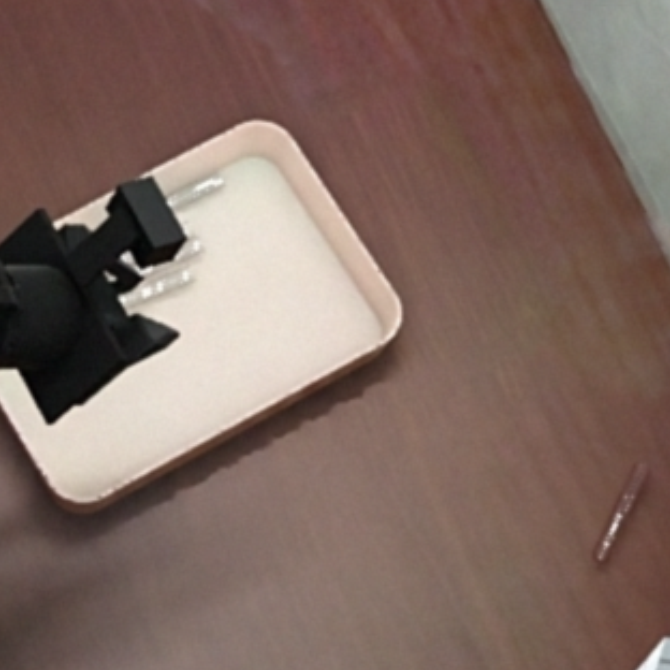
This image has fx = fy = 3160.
How far from the camera would you say the spot at pixel 563,265 is? 2.11 meters
Estimate depth: the spot at pixel 127,456. 2.02 meters
Report the depth value at the spot at pixel 312,123. 2.13 meters
For this image, determine the depth of the spot at pixel 108,80. 2.13 meters
Could you work out the distance between the spot at pixel 312,123 and the spot at pixel 563,265? 0.19 meters
